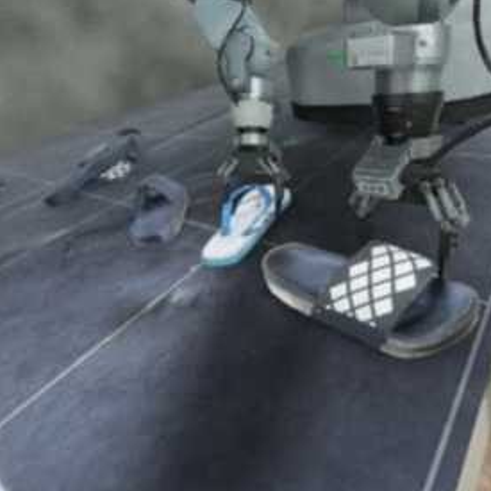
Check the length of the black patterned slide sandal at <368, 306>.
26.2 cm
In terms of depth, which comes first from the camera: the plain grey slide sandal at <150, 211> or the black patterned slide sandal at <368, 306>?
the black patterned slide sandal
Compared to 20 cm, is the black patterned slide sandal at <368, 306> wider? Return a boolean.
false
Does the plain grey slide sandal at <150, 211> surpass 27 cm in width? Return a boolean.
false
